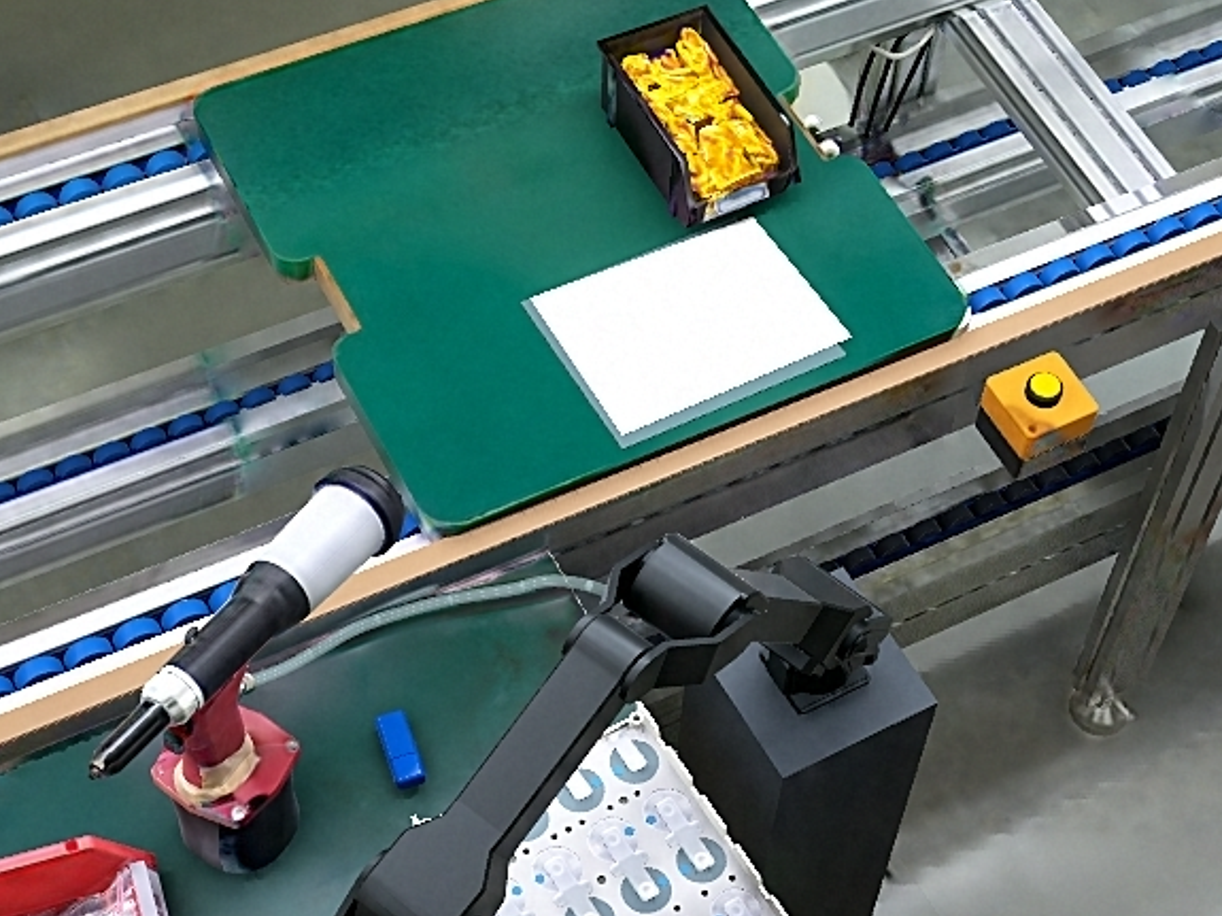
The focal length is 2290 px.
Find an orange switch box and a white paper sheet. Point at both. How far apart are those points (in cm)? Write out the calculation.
Orange switch box: pixel (1057, 413), depth ≈ 188.0 cm
White paper sheet: pixel (719, 279), depth ≈ 189.3 cm
Gap in the image plane ≈ 29.9 cm
Depth gap = 189.3 − 188.0 = 1.3 cm
Straight-line distance = √(gap in the image plane² + depth gap²) = √(29.9² + 1.3²) = 29.9 cm
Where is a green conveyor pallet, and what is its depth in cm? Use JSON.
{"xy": [457, 226], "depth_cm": 189.9}
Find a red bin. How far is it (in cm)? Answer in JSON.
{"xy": [90, 868], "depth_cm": 157.5}
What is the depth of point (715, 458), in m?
1.818
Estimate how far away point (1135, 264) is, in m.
1.963
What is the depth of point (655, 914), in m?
1.488
